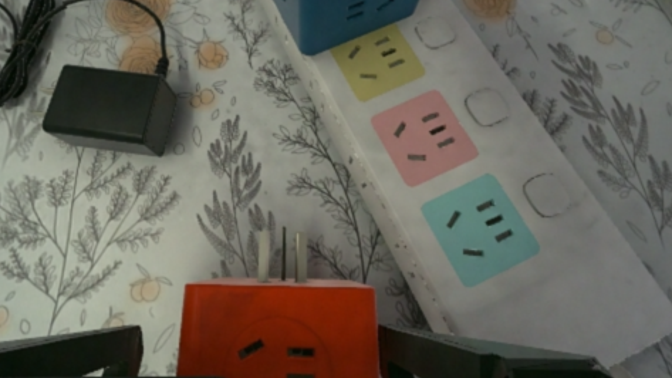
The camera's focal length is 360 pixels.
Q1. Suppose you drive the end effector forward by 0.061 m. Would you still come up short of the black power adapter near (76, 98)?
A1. No

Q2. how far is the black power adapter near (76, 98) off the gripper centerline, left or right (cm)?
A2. Left: 8.8 cm

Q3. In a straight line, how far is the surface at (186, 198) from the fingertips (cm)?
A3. 7.8 cm

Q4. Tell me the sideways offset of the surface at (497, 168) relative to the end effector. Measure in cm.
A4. Right: 9.6 cm

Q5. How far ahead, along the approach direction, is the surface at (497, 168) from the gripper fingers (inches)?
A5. 0.5 in

